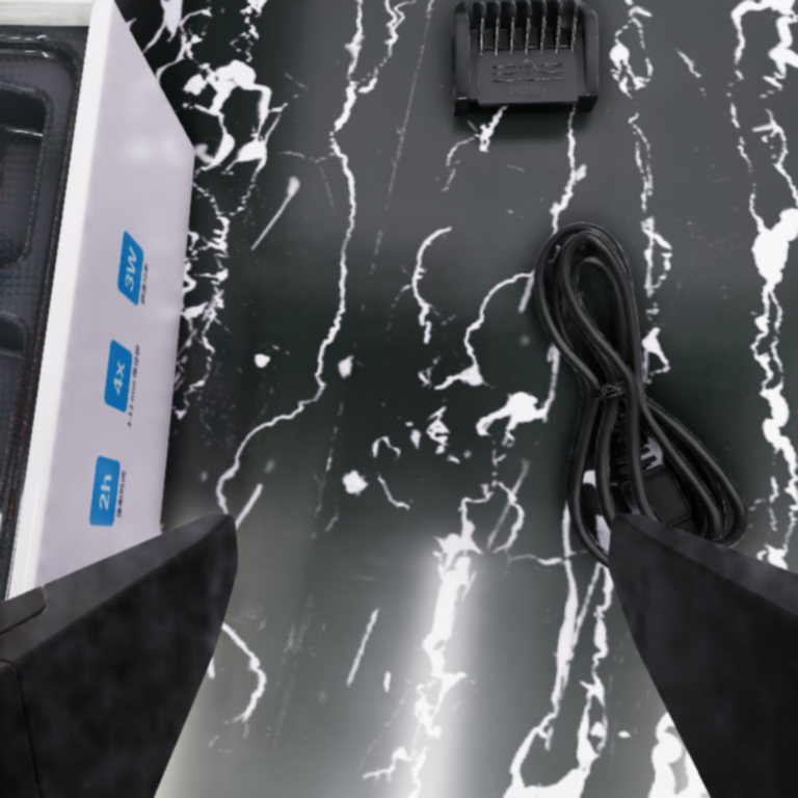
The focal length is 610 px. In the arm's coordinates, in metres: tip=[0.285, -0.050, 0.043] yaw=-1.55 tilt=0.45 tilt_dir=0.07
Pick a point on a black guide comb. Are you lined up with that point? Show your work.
Black guide comb: at (568, 50)
Spot straight below the gripper: (419, 535)
Offset right in the picture: about 0.051 m
Offset up in the picture: about 0.157 m
Picture right, in the arm's axes = (cos(yaw), sin(yaw)) = (cos(-1.55), sin(-1.55)) = (0.021, -1.000)
Picture up, in the arm's axes = (-sin(yaw), cos(yaw)) = (1.000, 0.021)
Move = offset right * picture right + offset up * picture up = 0.051 * (0.021, -1.000) + 0.157 * (1.000, 0.021) = (0.158, -0.048) m
Target = tip + move = (0.285, -0.050) + (0.158, -0.048) = (0.443, -0.098) m
Length of the move = sqrt(0.158^2 + (-0.048)^2) = 0.165 m
Lined up (within 0.02 m)? 0.165 >= 0.02, so no
